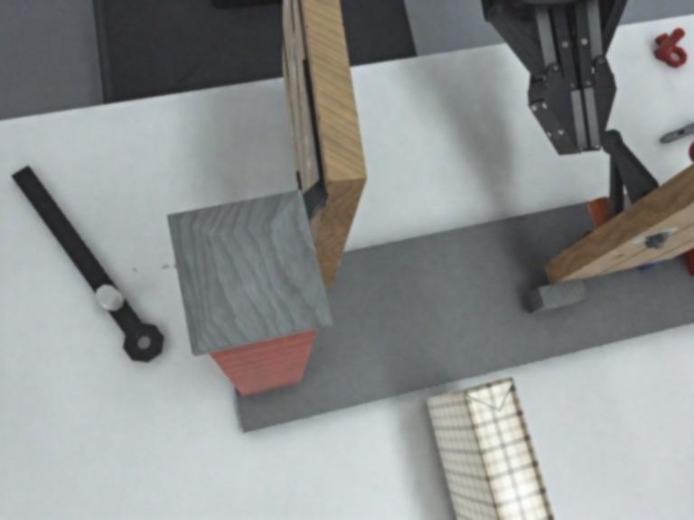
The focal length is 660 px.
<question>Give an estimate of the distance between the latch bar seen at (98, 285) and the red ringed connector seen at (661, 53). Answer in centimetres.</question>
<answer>48.7 centimeters</answer>
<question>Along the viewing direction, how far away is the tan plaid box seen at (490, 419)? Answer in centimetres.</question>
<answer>36.2 centimeters</answer>
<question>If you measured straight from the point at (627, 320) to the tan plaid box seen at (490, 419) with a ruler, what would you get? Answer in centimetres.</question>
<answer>18.0 centimeters</answer>
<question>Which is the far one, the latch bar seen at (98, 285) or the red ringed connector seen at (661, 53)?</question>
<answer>the red ringed connector</answer>
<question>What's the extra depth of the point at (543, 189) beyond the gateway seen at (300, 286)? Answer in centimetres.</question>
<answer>30.5 centimeters</answer>
